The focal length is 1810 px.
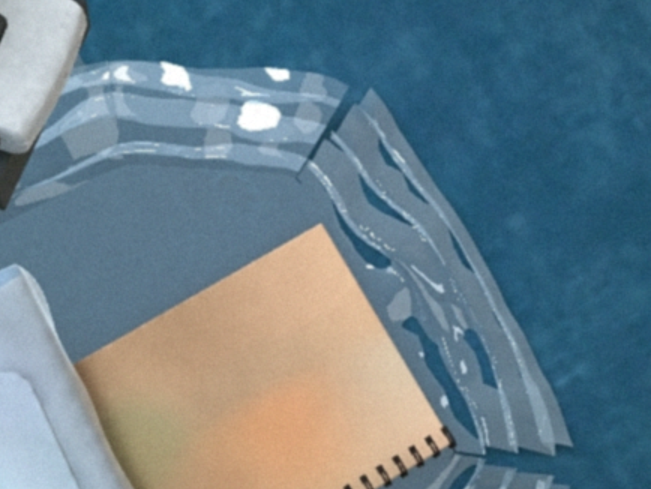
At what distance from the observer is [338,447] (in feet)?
3.334

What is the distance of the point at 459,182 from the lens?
106.4 centimetres

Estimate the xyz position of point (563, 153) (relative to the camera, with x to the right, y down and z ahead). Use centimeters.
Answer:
(14.1, -5.4, 107.4)

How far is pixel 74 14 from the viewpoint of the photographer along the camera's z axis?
709 mm

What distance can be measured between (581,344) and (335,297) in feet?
0.486

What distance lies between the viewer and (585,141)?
107.6 centimetres

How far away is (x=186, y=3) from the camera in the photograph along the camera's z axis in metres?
1.065

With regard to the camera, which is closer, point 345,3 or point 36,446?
point 36,446

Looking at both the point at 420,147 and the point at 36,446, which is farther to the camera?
the point at 420,147

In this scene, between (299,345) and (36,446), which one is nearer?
(36,446)

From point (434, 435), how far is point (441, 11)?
0.834 ft

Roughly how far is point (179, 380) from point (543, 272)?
223mm

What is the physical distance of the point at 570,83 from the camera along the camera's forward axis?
108.1cm

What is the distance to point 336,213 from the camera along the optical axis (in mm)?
1053

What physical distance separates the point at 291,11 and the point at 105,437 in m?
0.274

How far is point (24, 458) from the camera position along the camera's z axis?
36.92 inches

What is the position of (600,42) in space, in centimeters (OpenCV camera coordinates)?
(16.5, -12.1, 108.8)

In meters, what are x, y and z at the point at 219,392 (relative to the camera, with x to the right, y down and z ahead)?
(-0.059, 0.083, 1.014)

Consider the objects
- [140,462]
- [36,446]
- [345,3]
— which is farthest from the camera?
[345,3]

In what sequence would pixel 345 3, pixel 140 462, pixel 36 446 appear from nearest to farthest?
pixel 36 446 → pixel 140 462 → pixel 345 3

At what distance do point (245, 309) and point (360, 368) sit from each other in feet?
0.241

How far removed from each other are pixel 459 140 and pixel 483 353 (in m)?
0.127

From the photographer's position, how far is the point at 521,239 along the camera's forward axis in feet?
3.484
